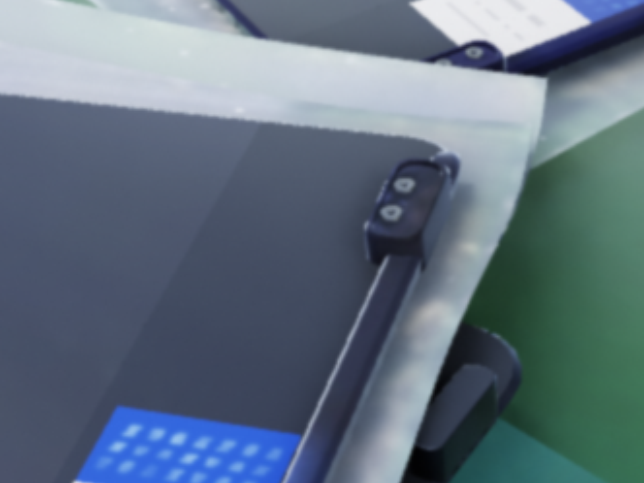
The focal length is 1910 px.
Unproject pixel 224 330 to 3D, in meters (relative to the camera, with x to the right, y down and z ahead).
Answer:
(-0.020, 0.018, 0.390)

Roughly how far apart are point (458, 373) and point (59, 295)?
86 mm

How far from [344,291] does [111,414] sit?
0.056 m

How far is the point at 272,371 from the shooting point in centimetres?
37.9

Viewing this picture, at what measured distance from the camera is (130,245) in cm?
41.6

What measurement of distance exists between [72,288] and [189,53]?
0.115 meters

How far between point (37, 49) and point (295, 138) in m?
0.094

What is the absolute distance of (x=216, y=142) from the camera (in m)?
0.443

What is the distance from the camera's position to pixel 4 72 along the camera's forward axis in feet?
1.611

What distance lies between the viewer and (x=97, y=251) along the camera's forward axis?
415 millimetres

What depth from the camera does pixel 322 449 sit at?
0.356 m

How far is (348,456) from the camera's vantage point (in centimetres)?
37.0

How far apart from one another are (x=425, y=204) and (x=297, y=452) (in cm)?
7.3

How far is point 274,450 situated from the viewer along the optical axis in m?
0.361

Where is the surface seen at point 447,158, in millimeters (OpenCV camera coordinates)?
(28, -18, 423)

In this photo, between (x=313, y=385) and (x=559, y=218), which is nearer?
(x=313, y=385)

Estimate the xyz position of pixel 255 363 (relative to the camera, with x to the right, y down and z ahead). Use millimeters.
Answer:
(-13, 24, 382)

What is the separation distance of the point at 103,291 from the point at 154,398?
0.037 meters

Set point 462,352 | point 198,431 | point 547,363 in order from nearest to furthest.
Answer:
1. point 198,431
2. point 462,352
3. point 547,363

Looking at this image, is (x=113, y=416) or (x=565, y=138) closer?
(x=113, y=416)

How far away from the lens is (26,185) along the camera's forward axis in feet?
1.434

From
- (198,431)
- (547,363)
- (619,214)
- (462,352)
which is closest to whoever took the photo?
(198,431)
